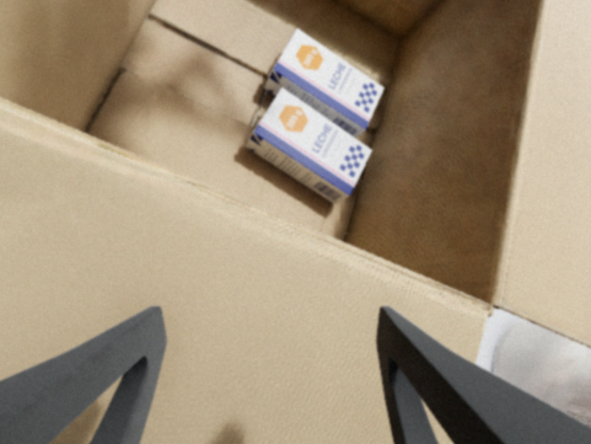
Q: Camera distance of the point at (302,119)?
A: Approx. 38.7 cm
Q: Measure how far the white blue carton @ (289,126) and the point at (294,370) are from each other.
A: Approx. 26.7 cm
Q: Which of these is closer to the viewer: the point at (275,23) or the white blue carton @ (289,126)?
A: The white blue carton @ (289,126)
Q: How far away does the point at (324,391) sit from the point where this was shot?
A: Approx. 17.3 cm
Q: Is the point at (365,415) nearer to the point the photo was taken from than the point at (180,67)? True or false?
A: True
Q: From this vantage point, how far off is the point at (294,370)?
A: Approx. 16.9 cm
